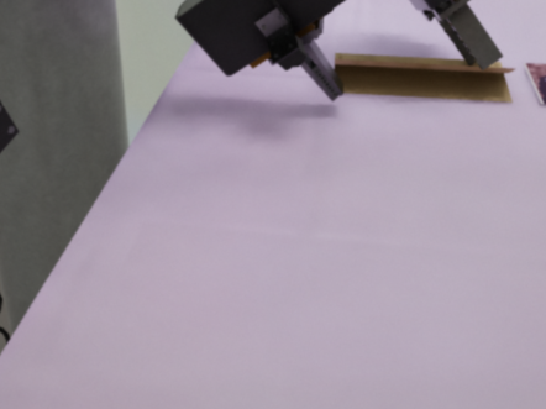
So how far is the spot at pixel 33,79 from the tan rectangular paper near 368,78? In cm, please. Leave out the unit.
34.5
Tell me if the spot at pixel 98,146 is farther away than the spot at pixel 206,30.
yes
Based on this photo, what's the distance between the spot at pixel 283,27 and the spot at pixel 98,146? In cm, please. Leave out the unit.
31.2
